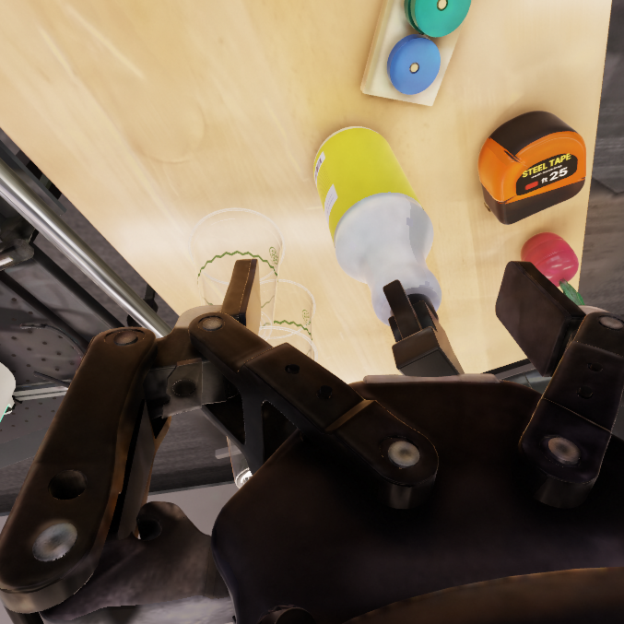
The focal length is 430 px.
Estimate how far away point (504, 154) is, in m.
0.354
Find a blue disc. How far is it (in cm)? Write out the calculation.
Location: (416, 82)
Edge pixels: (394, 45), (432, 82)
Size in pixels = √((432 - 394)² + (82 - 45)²) = 53 px
True size ≈ 3.8 cm
Distance = focal length · true size / size in pixels = 430 · 3.8 / 53 = 30.8 cm
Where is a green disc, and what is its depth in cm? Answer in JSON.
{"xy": [421, 2], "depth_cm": 27.5}
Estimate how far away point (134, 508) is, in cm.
7.9
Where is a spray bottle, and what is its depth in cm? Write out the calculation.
Location: (371, 180)
Edge pixels: (331, 238), (423, 209)
Size in pixels = √((423 - 331)² + (238 - 209)²) = 96 px
True size ≈ 6.4 cm
Distance = focal length · true size / size in pixels = 430 · 6.4 / 96 = 28.7 cm
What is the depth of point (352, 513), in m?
0.065
